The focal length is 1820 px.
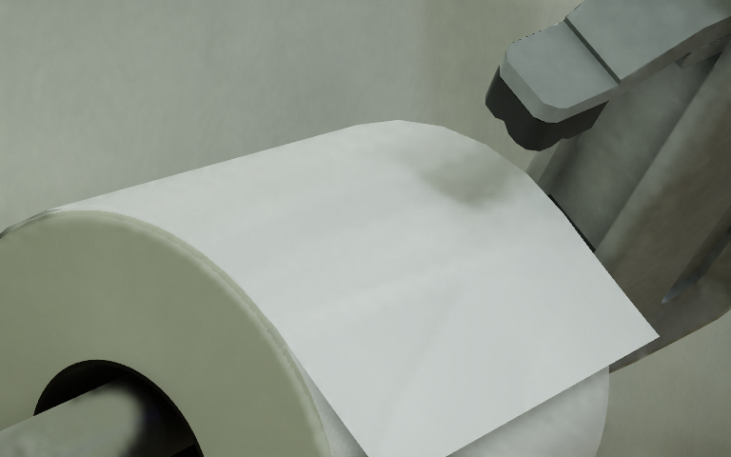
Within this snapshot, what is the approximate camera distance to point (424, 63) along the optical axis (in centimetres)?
62.5

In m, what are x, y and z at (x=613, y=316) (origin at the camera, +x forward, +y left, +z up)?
(0.386, -0.053, -0.019)

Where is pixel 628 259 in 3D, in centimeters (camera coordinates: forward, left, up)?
(43.2, -6.2, -0.7)

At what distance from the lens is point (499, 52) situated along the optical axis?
27.08 inches

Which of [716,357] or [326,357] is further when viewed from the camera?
[716,357]

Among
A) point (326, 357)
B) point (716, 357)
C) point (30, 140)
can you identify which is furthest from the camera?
point (716, 357)

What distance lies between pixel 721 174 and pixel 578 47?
74 mm

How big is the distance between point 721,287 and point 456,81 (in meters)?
0.183

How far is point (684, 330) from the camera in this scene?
500mm

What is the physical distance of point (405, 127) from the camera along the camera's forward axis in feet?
1.352

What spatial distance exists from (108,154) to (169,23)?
42 mm

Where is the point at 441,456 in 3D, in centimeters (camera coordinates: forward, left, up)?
(32.4, -1.3, -4.0)

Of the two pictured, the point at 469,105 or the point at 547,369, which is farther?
the point at 469,105

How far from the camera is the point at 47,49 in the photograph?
0.423 meters

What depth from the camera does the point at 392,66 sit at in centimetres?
60.0

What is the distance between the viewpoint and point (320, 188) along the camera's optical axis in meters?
0.363

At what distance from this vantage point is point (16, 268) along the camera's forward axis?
0.354 meters

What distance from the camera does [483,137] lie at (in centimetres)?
68.1

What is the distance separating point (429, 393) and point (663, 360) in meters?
0.631

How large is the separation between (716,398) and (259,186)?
0.745 meters

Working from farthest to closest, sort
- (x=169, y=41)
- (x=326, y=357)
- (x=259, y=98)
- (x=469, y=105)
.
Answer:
1. (x=469, y=105)
2. (x=259, y=98)
3. (x=169, y=41)
4. (x=326, y=357)

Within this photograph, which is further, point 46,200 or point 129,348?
point 46,200

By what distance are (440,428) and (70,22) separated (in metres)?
0.157
